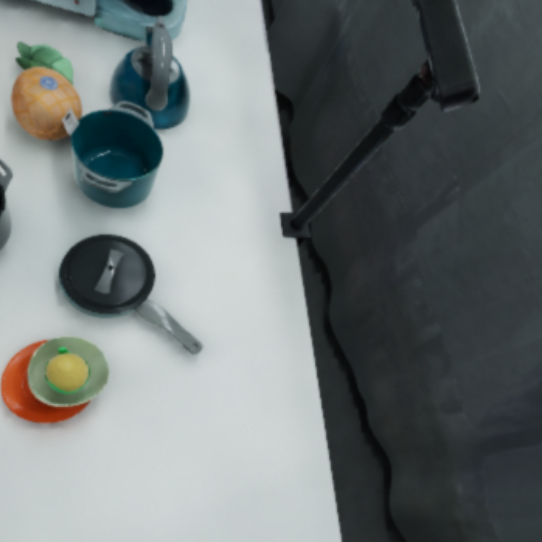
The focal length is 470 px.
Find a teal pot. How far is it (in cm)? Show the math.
Location: (103, 159)
Edges: (117, 102), (117, 208)
Size in pixels = 208 - 102 = 106 px
Physical size: about 14.4 cm
Distance from the camera = focal length * physical size / size in pixels = 470 * 14.4 / 106 = 63.8 cm
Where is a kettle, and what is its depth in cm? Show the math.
Location: (168, 98)
Edges: (108, 95), (181, 65)
Size in pixels = sqrt((181 - 108)^2 + (95 - 65)^2) = 79 px
Physical size: about 12.1 cm
Distance from the camera = focal length * physical size / size in pixels = 470 * 12.1 / 79 = 72.0 cm
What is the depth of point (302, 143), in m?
1.702
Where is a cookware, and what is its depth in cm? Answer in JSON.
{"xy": [107, 280], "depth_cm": 59.8}
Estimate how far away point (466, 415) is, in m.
1.126
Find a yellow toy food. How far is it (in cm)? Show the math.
Location: (70, 370)
Edges: (52, 388), (81, 357)
Size in pixels = sqrt((81 - 52)^2 + (388 - 357)^2) = 42 px
Physical size: about 4.7 cm
Distance from the camera = focal length * physical size / size in pixels = 470 * 4.7 / 42 = 52.6 cm
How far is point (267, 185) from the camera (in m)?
0.813
